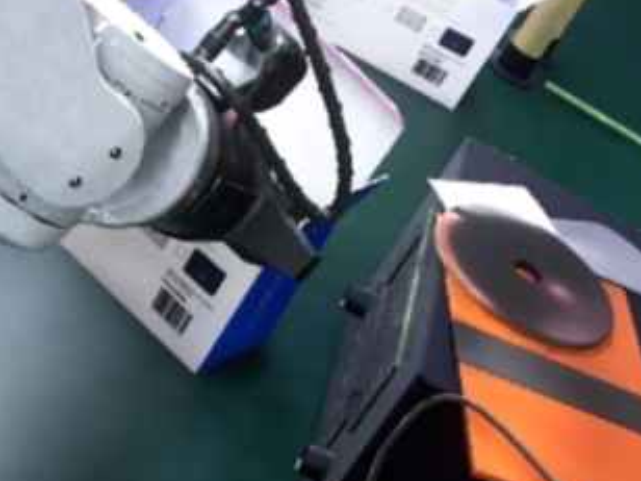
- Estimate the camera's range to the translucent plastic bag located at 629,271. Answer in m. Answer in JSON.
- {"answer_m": 1.116}
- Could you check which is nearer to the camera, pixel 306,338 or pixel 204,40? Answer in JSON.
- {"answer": "pixel 204,40"}
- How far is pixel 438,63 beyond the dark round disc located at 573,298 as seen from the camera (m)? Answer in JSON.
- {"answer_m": 0.470}
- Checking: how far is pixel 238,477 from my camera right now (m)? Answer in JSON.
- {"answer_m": 1.054}
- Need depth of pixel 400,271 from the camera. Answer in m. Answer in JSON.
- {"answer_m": 1.124}
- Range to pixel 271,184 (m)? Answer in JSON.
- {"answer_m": 0.917}
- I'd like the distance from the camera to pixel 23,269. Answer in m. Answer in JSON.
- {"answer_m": 1.103}
